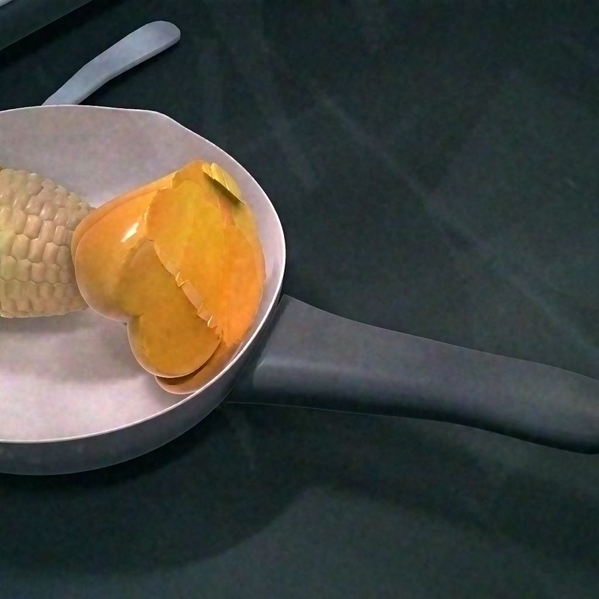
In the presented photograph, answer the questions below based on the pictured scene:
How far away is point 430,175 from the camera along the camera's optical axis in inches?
15.03

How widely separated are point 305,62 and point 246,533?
18.6 cm

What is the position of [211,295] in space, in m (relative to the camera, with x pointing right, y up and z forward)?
(-0.021, 0.001, 0.294)

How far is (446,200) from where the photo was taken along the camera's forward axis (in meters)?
0.37

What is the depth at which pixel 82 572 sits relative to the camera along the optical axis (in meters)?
0.28

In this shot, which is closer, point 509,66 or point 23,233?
point 23,233

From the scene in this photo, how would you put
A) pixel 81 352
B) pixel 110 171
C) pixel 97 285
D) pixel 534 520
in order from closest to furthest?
pixel 97 285 < pixel 534 520 < pixel 81 352 < pixel 110 171

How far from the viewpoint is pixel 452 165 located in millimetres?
385

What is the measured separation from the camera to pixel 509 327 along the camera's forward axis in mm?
341

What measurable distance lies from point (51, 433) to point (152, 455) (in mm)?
26

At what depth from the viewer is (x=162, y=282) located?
0.28 metres

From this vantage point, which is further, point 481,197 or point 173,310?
point 481,197

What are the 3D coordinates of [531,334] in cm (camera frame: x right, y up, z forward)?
(6.5, -1.0, 34.0)

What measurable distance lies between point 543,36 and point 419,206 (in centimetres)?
10.3

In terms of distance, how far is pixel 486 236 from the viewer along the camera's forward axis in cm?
36.5

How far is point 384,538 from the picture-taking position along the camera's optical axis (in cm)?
29.4

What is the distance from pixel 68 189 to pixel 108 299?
0.09 m
